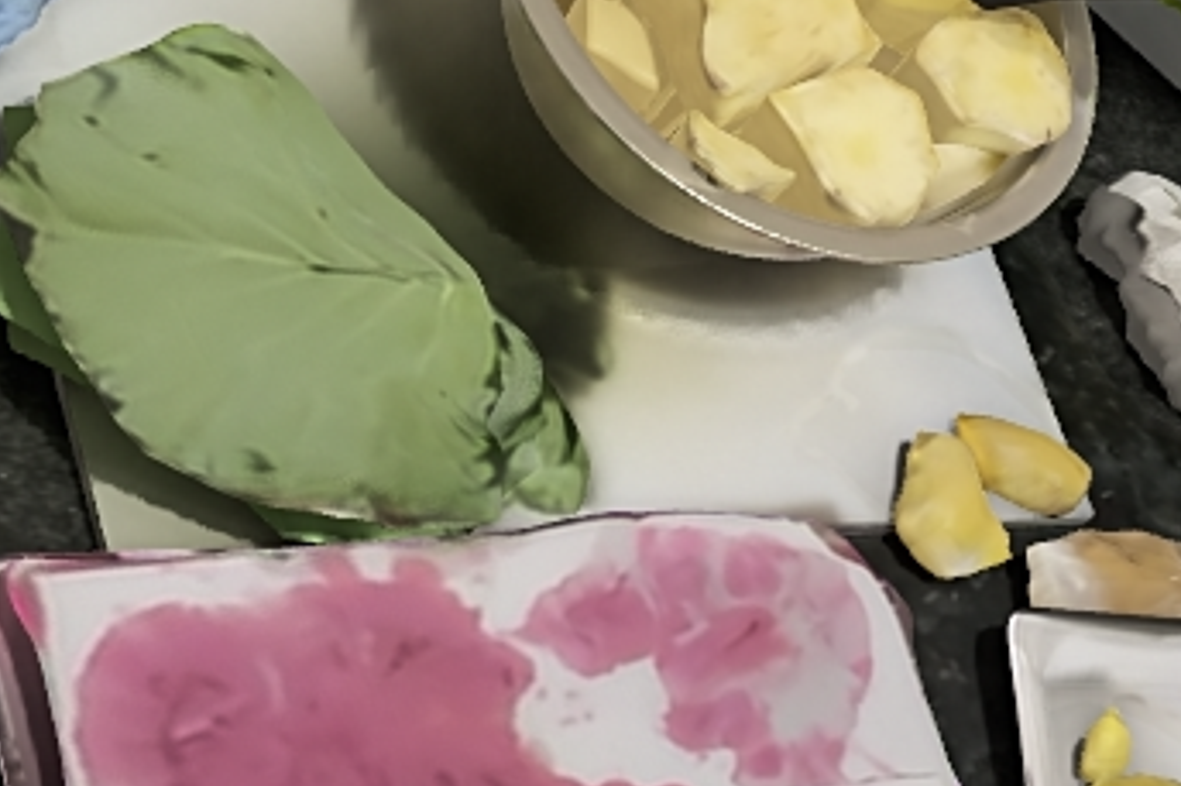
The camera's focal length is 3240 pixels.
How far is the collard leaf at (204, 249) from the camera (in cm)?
134.2
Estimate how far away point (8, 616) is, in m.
1.278
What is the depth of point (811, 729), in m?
1.360
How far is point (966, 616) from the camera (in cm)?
144.3
